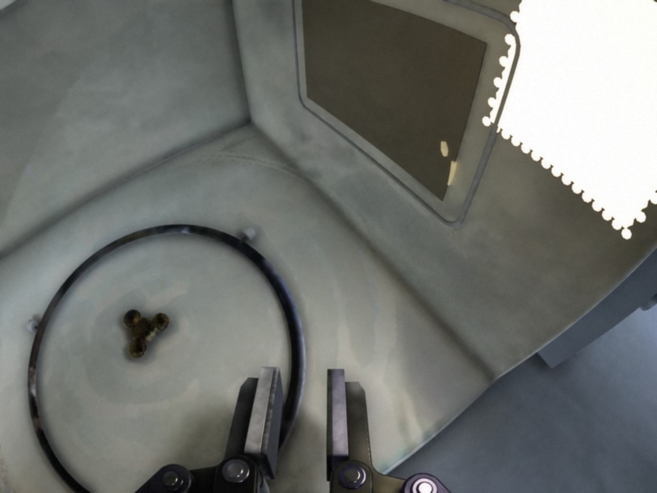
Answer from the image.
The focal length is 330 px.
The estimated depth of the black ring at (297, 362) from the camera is 151 mm.
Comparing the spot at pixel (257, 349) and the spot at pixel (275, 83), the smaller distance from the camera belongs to the spot at pixel (257, 349).
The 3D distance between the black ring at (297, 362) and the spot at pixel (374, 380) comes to 38 mm.
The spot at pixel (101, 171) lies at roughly 224 mm from the camera.
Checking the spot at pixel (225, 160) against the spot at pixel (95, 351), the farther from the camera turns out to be the spot at pixel (225, 160).
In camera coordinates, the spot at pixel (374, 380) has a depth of 150 mm.
